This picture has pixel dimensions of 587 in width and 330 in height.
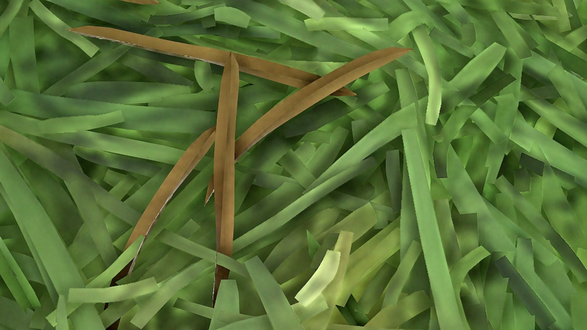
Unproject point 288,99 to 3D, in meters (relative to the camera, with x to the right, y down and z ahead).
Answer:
(-0.001, -0.017, 0.278)

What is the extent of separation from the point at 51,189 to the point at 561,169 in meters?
0.148

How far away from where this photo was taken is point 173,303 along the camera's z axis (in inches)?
10.27

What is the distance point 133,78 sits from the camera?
0.306 m

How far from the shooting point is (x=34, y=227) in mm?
255

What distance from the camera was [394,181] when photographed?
0.281m

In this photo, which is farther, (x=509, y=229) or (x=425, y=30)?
(x=425, y=30)

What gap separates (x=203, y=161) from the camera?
28.5cm

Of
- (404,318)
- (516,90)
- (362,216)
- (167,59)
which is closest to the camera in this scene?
(404,318)

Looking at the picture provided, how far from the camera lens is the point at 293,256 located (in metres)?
0.261

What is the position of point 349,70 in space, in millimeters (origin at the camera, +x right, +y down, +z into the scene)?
(15, -25, 281)

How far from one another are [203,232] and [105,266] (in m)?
0.025

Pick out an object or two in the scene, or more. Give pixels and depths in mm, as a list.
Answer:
- brown wilted leaf (219, 58): 286 mm

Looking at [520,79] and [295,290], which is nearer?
[295,290]

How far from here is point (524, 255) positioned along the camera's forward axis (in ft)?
0.939

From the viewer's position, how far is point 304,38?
0.991 ft

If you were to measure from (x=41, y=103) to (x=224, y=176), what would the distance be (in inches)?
2.20
